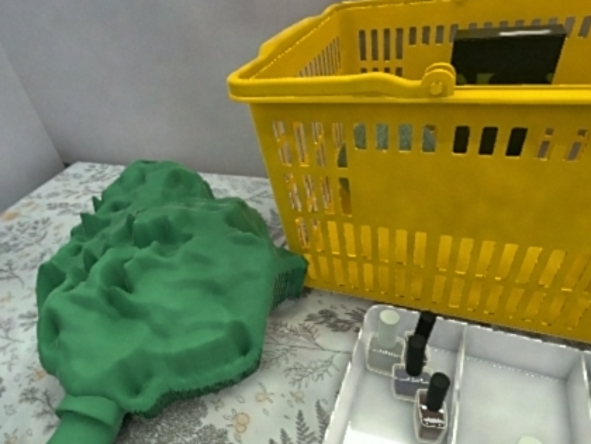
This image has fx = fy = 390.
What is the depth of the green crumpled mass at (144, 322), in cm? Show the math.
Real size ~ 26.4 cm
Edges: (77, 412), (239, 197)
Size in the image = sqrt((239 - 77)**2 + (412 - 197)**2) = 269 px
Distance = focal length * real size / size in the image = 390 * 26.4 / 269 = 38.3 cm
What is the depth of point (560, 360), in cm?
30.4
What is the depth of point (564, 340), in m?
0.343
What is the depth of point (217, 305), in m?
0.341
